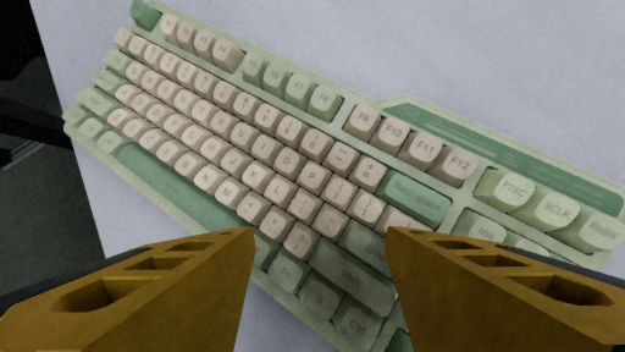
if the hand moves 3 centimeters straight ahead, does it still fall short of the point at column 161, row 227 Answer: Yep.
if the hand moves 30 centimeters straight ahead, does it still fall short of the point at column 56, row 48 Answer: Nope.
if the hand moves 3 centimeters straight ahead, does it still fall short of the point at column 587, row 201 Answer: Nope.
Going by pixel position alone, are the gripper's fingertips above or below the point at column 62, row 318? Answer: Above.
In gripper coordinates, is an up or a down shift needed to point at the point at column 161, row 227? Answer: Down.
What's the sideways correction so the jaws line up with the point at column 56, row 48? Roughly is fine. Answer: Left: 30 centimeters.
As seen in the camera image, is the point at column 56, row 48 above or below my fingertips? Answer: Above.
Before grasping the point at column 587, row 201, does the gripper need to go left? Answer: Nope.
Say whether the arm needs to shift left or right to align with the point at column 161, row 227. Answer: Left.
